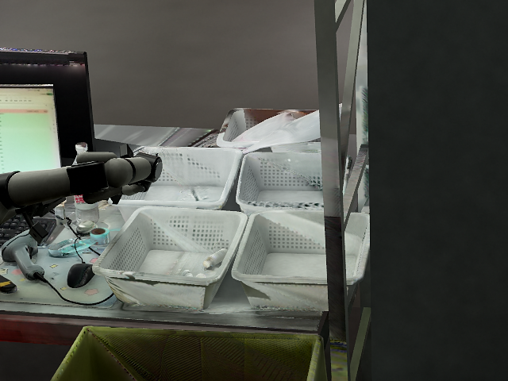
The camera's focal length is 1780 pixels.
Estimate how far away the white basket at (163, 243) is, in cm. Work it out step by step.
Real size ≈ 32.9 cm
Edges: (104, 250), (231, 261)
Apparent size = √((231 − 104)² + (261 − 250)²) = 127 px
Distance from the camera = focal length × real size / apparent size = 1780 × 32.9 / 127 = 461.1 cm
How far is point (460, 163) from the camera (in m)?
3.66
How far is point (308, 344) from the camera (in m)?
4.23
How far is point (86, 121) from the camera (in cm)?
494.0
